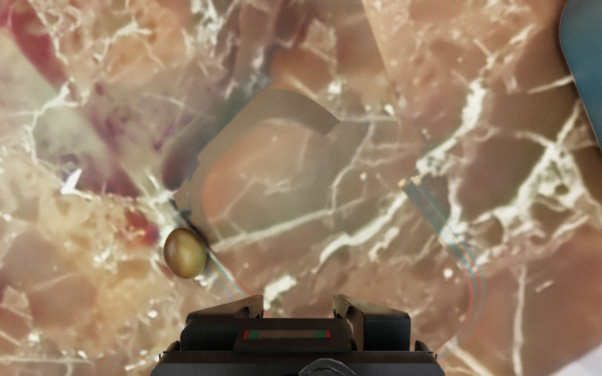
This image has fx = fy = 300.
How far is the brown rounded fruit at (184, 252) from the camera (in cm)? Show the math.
Physical size ≈ 4.4 cm
Opposite edges: (184, 228), (184, 279)
Size in the image = 279 − 228 = 51 px
Depth = focal length × physical size / size in the image = 300 × 4.4 / 51 = 25.9 cm
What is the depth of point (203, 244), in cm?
25.5
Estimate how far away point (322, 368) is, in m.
0.102
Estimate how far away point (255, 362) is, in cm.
10.2
